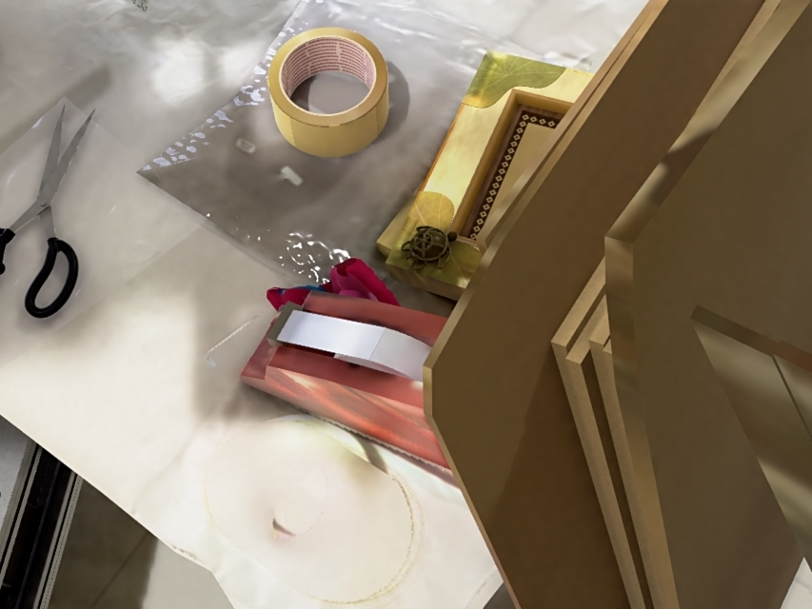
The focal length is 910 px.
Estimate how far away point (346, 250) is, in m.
0.71
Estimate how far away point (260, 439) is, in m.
0.66
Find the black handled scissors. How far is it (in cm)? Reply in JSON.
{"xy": [55, 180], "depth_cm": 76.2}
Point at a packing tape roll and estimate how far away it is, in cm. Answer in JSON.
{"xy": [316, 54], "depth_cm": 76.1}
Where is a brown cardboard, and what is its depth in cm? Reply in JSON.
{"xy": [544, 266], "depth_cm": 46.0}
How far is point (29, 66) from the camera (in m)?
0.83
